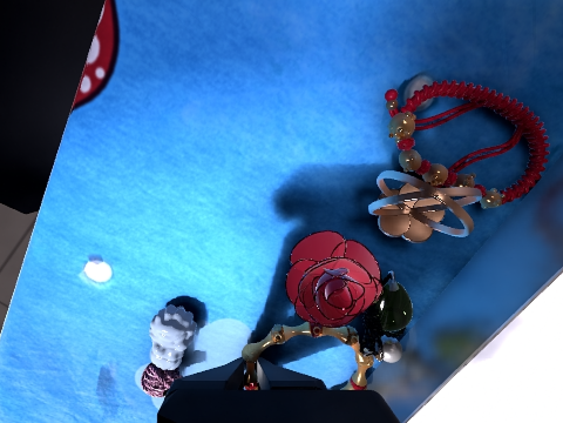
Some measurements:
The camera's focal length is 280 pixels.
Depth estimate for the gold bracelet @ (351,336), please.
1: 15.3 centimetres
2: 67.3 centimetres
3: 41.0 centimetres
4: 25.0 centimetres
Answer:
1
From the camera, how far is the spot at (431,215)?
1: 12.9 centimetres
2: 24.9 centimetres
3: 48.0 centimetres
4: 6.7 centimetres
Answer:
1
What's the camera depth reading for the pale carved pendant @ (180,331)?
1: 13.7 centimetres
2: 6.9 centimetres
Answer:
1
